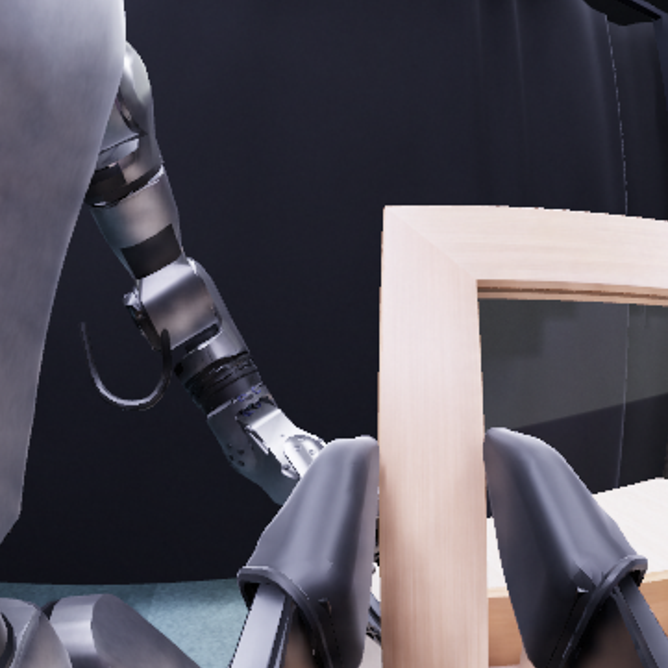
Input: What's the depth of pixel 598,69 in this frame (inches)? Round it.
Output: About 54 in.
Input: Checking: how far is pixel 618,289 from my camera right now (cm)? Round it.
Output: About 10 cm.
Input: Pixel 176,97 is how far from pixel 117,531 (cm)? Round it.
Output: About 123 cm.
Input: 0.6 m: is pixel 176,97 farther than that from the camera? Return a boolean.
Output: True
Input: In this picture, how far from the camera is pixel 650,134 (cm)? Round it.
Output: About 140 cm.
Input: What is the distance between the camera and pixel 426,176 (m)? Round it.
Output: About 1.25 m.
